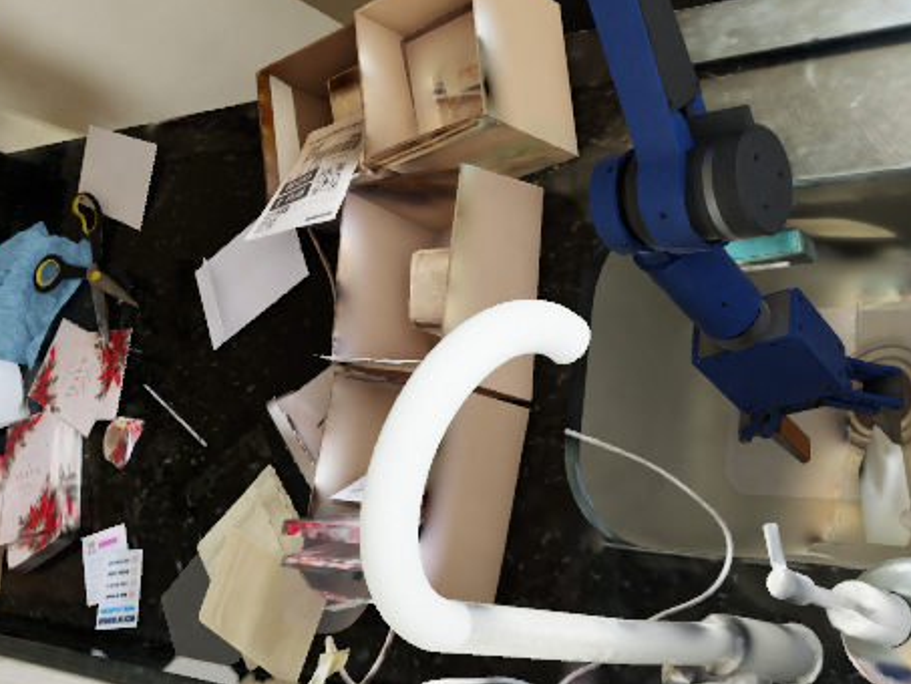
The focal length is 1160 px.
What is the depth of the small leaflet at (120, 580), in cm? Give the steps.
True span ≈ 8.0 cm
Endpoints: (116, 627), (123, 551)
Apparent span = √((123 - 116)² + (627 - 551)²) = 76 px
Distance = focal length × true span / apparent span = 1160 × 8.0 / 76 = 122.1 cm
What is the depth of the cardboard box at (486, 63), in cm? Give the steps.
True span ≈ 17.8 cm
Endpoints: (360, 70), (566, 59)
Apparent span = √((566 - 360)² + (70 - 59)²) = 206 px
Distance = focal length × true span / apparent span = 1160 × 17.8 / 206 = 100.2 cm
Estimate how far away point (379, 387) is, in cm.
100.4
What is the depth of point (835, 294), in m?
1.040
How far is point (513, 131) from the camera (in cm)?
94.2
